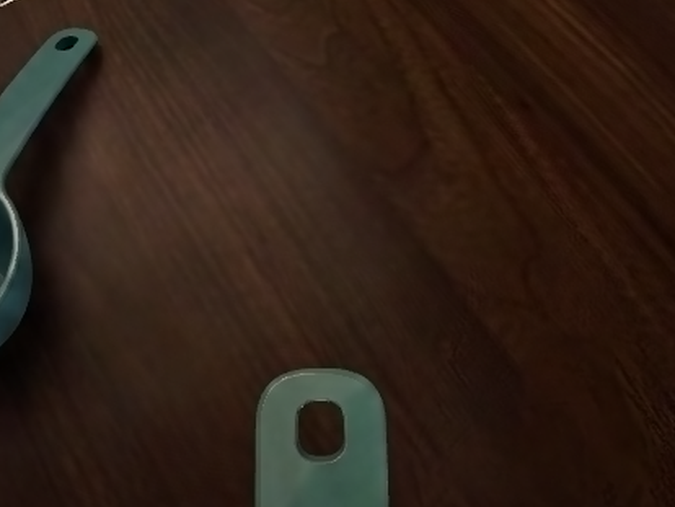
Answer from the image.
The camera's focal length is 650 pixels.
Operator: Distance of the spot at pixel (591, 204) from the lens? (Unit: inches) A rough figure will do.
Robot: Roughly 8 inches
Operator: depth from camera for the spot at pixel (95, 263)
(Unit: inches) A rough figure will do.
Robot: Roughly 8 inches
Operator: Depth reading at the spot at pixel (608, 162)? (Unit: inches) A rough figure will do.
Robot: Roughly 8 inches
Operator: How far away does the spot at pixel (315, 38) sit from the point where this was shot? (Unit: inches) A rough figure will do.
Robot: Roughly 9 inches
